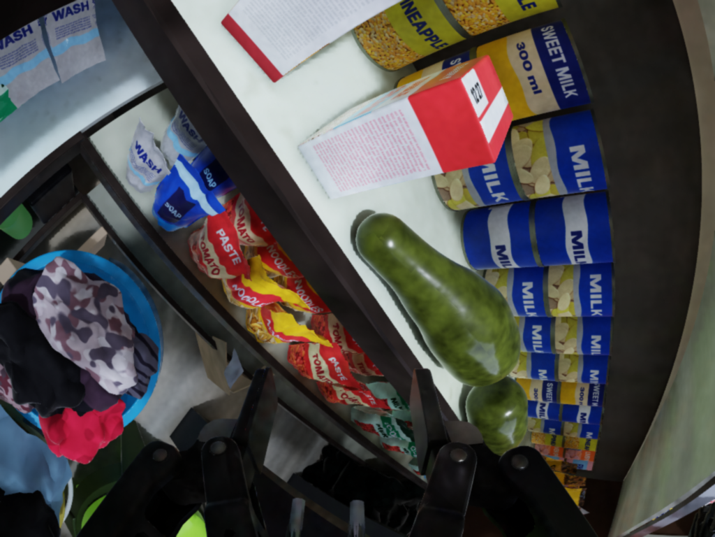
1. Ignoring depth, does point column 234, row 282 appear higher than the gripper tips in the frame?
Yes
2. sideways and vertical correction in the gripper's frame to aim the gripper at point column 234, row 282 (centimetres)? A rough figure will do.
15 centimetres left, then 8 centimetres down
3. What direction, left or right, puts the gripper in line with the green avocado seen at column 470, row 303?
Right
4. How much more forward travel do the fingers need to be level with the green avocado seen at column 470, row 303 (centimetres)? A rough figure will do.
9 centimetres
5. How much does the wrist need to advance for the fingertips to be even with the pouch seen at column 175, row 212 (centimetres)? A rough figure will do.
23 centimetres
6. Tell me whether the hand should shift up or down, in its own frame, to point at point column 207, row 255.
Down
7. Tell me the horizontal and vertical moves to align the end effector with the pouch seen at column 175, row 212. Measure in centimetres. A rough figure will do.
20 centimetres left, then 2 centimetres up
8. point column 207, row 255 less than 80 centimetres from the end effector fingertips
Yes
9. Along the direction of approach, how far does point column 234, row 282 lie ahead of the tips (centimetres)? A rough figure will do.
25 centimetres
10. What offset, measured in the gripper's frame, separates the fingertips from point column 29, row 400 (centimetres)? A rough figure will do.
40 centimetres left, then 15 centimetres down, then 6 centimetres forward
